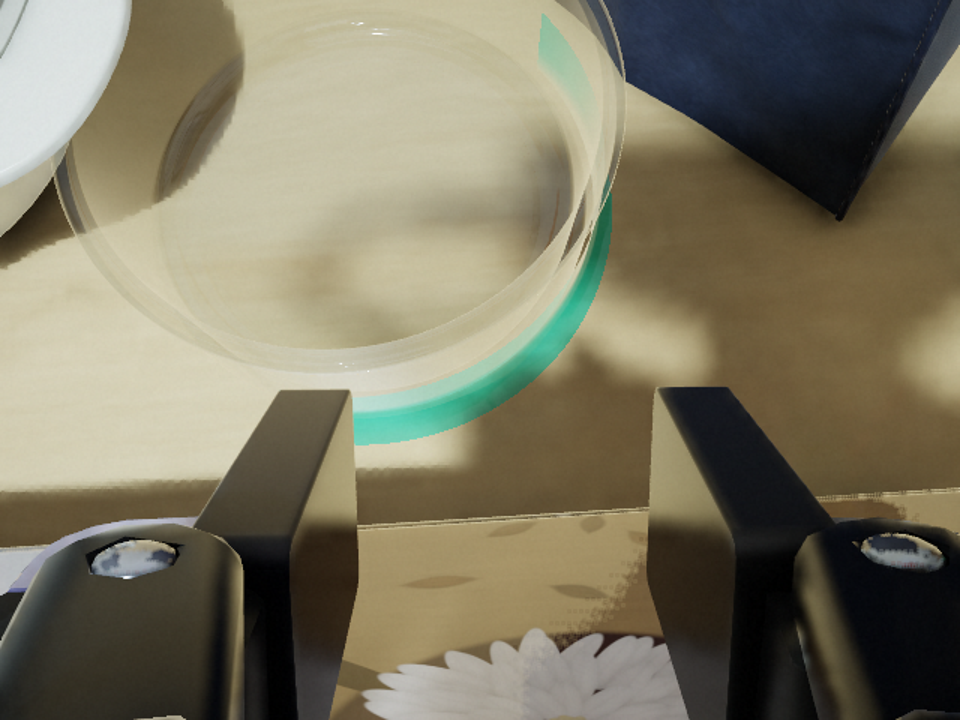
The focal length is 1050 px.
What depth does the camera see the surface at x=390, y=503 at?
[a] 31.0 cm
[b] 14.8 cm
a
What is the vertical displacement of the surface at x=918, y=513 from the gripper axis in the tool frame?
[a] 4.0 cm up
[b] 4.0 cm down
b
To point the jaws dead-on at the surface at x=390, y=503, how much should they move horizontally and vertically in the gripper frame?
[a] 2.9 cm left; 8.4 cm down
[b] 2.9 cm right; 8.4 cm down
[c] 2.9 cm right; 8.4 cm up
[d] 2.9 cm left; 8.4 cm up
a
Tell me whether the surface at x=867, y=477 is left or right of the end effector.
[a] right
[b] left
a
how much left or right till im lined up with the surface at x=918, y=513
[a] 7.9 cm right
[b] 7.9 cm left
a
